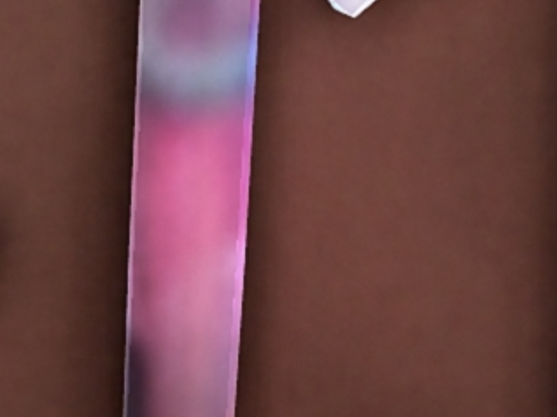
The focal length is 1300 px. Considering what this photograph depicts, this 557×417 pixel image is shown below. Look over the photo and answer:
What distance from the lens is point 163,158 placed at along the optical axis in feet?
0.398

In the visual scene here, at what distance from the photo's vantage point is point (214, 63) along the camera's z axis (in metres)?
0.120

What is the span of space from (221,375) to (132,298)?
0.45 inches

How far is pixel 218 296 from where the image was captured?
0.124 meters

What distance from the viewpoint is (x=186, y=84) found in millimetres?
120

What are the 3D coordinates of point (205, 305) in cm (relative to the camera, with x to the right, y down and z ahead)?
(-0.7, 0.9, 12.4)

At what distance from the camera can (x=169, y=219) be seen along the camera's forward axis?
0.401 ft

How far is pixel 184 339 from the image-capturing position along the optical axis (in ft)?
0.406

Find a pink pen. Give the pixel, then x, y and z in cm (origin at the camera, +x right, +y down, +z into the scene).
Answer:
(204, 184), at (-0.7, -0.2, 12.2)

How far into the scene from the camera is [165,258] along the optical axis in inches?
4.83

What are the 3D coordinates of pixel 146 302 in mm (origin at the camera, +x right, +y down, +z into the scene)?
(-12, 9, 124)

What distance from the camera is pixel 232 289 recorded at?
4.94 inches
